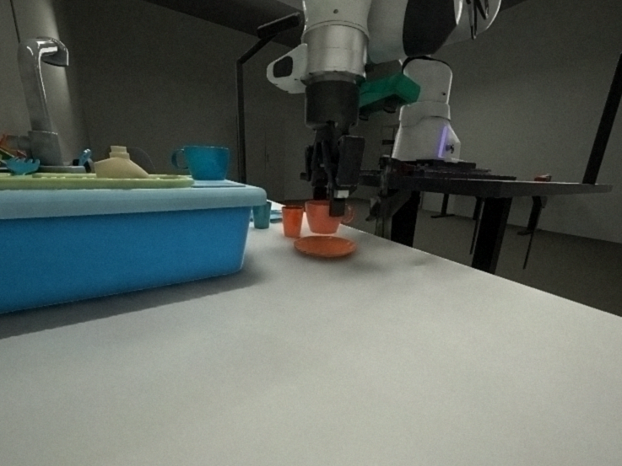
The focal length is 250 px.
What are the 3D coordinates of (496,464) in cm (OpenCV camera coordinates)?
(8.2, 10.2, 11.0)

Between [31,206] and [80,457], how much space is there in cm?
16.9

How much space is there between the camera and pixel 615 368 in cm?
16.8

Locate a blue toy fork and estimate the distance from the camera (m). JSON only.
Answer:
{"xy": [10, 164], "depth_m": 0.271}

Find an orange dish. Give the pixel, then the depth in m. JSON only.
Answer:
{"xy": [313, 249], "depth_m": 0.382}

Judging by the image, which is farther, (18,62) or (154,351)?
(18,62)

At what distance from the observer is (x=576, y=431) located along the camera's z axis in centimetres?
12.5

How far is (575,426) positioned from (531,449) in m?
0.04

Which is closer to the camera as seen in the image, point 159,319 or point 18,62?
point 159,319

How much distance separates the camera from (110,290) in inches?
9.22

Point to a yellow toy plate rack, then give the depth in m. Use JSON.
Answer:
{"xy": [1, 184], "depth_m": 0.180}

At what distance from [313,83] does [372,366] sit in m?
0.32

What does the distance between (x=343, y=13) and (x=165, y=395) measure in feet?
1.27

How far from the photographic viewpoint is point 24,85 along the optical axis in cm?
28.6

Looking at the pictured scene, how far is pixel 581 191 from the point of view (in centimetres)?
62.5

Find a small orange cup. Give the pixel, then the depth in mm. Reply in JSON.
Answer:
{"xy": [294, 217], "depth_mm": 441}

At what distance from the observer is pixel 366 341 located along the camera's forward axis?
0.610ft

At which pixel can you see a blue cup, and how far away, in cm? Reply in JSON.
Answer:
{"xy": [205, 163], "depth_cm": 32.4}

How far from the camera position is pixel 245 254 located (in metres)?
0.36

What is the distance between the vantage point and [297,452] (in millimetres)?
112

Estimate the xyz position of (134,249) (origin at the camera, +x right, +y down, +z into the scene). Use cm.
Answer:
(-16.2, 1.5, 23.0)

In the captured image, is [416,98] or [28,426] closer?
[28,426]

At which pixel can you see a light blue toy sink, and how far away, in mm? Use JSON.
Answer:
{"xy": [127, 204], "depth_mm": 206}
